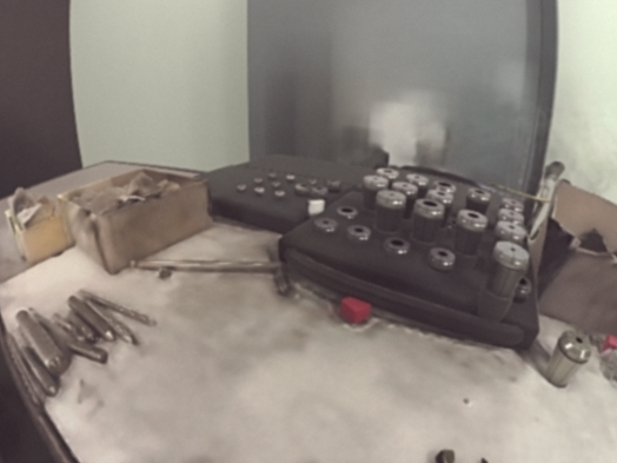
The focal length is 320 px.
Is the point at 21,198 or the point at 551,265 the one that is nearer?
the point at 551,265

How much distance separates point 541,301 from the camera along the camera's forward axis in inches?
9.98

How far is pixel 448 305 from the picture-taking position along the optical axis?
23.8cm

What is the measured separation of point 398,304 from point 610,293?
0.214 meters

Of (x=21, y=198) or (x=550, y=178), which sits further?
(x=550, y=178)

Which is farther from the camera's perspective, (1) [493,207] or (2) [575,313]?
(1) [493,207]

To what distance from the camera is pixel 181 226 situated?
0.367 meters

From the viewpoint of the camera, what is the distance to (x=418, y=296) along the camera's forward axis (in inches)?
9.80

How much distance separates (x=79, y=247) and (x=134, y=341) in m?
0.224

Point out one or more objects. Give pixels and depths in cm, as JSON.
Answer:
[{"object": "cardboard box", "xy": [159, 213], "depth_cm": 33.3}, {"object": "tray collet", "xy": [473, 235], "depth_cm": 25.7}, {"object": "small open carton", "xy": [42, 242], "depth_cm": 31.4}]

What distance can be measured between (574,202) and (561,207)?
21 millimetres

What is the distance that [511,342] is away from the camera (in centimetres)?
20.4

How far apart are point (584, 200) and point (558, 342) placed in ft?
0.791

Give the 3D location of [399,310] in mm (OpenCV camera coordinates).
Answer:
(71, 60, 234)

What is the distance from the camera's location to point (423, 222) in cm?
27.9

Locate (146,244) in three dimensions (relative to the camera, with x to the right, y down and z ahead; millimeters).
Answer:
(-181, 12, 325)

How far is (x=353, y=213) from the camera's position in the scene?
13.90 inches

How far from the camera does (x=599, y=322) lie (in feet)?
0.701
